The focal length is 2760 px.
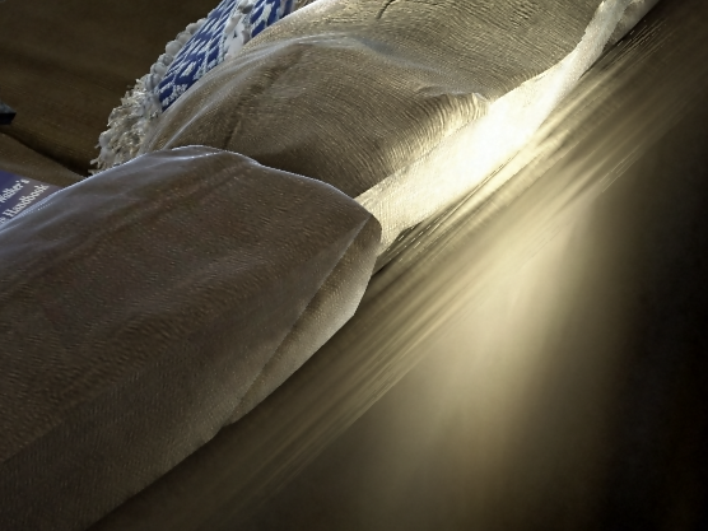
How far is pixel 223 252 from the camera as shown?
62.15 inches

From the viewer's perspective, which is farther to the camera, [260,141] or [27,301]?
[260,141]

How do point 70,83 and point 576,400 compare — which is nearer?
point 576,400

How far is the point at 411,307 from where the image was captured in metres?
1.755

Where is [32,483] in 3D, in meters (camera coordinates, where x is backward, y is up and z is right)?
(-1.429, -0.113, -0.167)

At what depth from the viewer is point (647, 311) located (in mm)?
2111

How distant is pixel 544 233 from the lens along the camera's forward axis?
1.893 metres

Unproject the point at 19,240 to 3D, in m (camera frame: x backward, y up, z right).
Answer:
(-1.589, 0.015, -0.193)

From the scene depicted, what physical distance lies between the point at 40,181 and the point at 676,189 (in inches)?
24.84

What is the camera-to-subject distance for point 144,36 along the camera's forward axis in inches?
107.19

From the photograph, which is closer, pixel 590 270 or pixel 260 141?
pixel 260 141

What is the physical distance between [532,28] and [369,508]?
367mm

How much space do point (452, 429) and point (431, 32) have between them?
274 mm

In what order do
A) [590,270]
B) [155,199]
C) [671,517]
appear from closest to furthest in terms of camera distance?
[155,199], [590,270], [671,517]

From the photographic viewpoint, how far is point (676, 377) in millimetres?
2209

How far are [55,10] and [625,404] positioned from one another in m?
0.887

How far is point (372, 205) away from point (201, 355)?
237mm

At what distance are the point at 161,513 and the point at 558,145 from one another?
1.662 feet

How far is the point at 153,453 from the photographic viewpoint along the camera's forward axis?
1.541 m

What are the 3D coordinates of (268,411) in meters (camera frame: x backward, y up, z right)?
(-1.634, -0.087, -0.051)

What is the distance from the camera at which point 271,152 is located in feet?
5.649

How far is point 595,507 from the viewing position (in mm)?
2122

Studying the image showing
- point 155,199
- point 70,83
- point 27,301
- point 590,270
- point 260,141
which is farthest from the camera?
point 70,83
